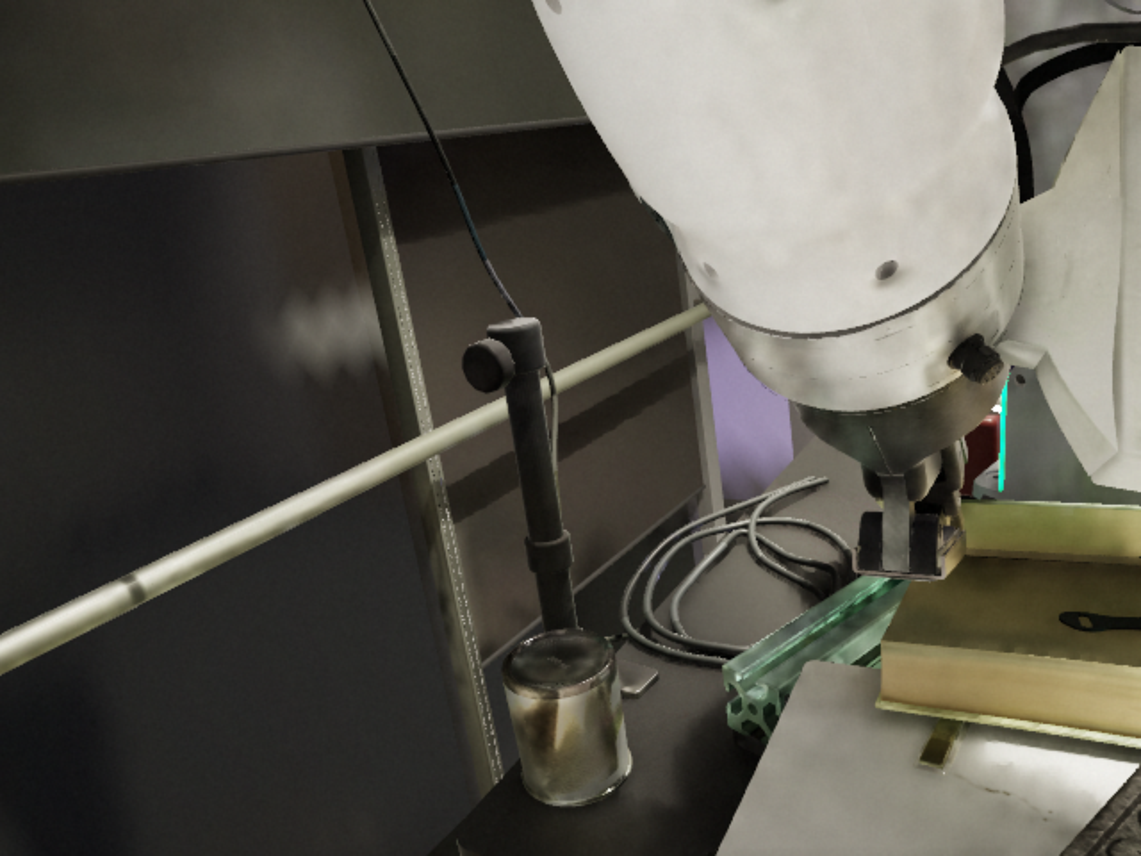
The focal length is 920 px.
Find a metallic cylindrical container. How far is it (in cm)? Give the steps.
Pixel: (560, 699)
Edges: (552, 631), (585, 803)
Size in the image = √((585 − 552)² + (803 − 631)²) = 175 px
Actual size ≈ 9.1 cm
Depth = focal length × actual size ÷ size in the image = 920 × 9.1 ÷ 175 = 47.8 cm
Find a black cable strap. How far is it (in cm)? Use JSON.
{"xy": [1102, 621], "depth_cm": 41.3}
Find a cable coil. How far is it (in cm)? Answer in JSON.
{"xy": [710, 518], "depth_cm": 76.5}
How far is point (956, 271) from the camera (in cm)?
21.9
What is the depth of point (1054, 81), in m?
0.49
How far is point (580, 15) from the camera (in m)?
0.16
